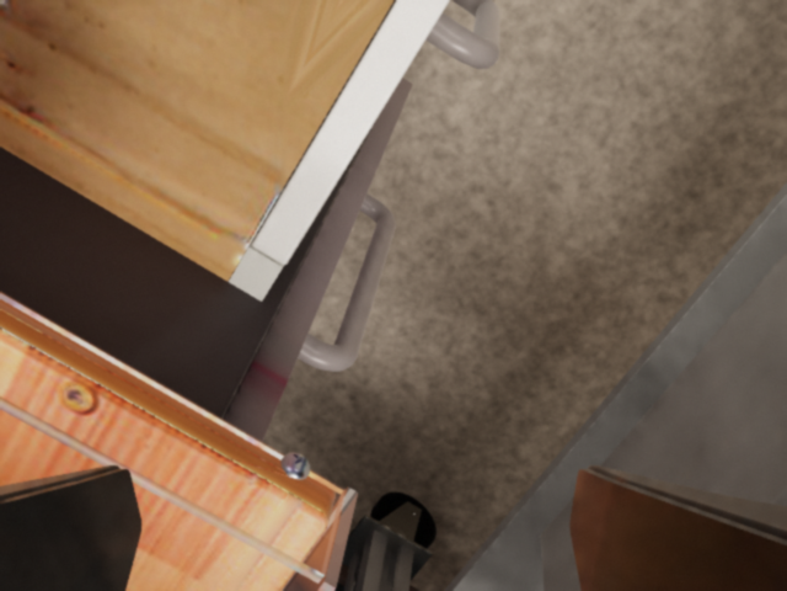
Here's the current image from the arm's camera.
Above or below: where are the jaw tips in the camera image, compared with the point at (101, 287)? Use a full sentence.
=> The jaw tips appear below the point at (101, 287) in the camera image.
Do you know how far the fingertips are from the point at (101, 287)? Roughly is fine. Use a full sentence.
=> The distance from the fingertips to the point at (101, 287) is 15 centimeters.
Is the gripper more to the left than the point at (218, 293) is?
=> No.
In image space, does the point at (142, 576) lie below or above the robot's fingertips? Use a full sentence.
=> The point at (142, 576) appears below the robot's fingertips in the picture.
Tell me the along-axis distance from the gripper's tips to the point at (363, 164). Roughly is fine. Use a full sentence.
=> For the fingertips to be even with the point at (363, 164), the arm must advance 33 centimeters.
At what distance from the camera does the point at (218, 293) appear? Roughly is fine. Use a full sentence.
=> The point at (218, 293) is at a depth of 28 centimeters.
